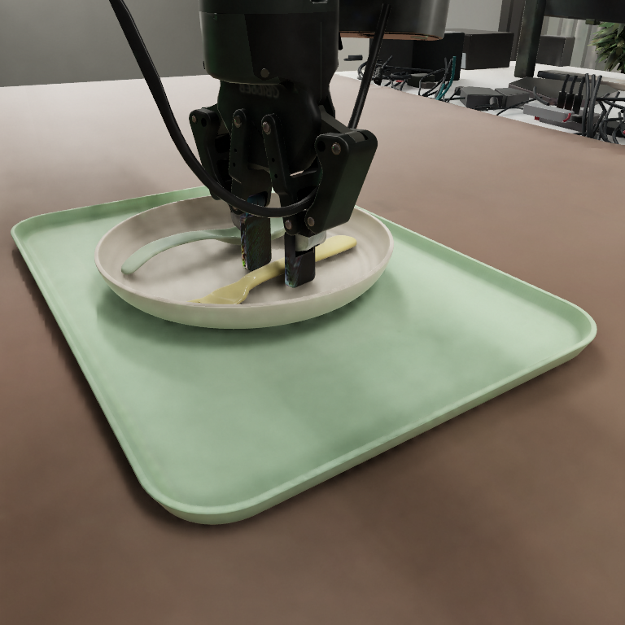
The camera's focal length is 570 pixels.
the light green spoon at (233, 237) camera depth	41.6 centimeters
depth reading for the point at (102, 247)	38.0 centimeters
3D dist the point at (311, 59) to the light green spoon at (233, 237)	15.3 centimeters
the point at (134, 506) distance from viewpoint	23.0 centimeters
